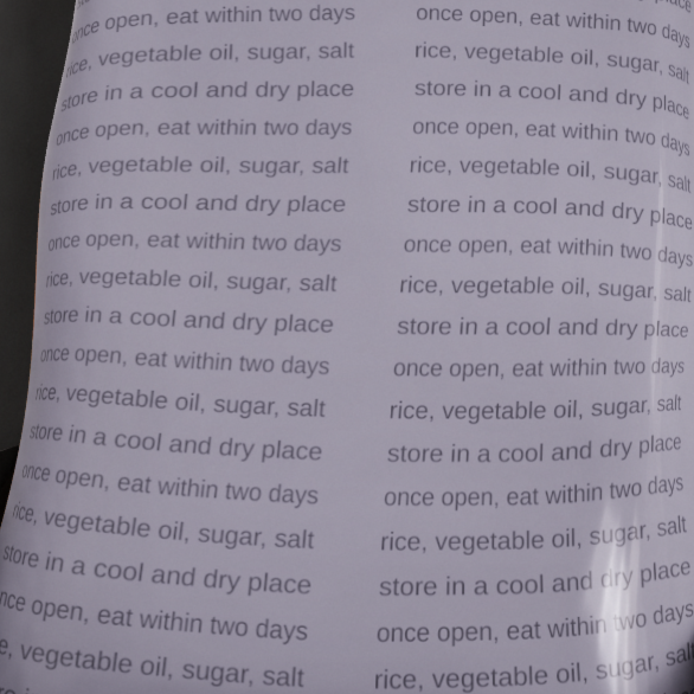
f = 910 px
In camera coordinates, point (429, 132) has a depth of 4.1 inches.
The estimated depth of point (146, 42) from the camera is 4.2 inches.
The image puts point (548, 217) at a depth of 4.1 inches.
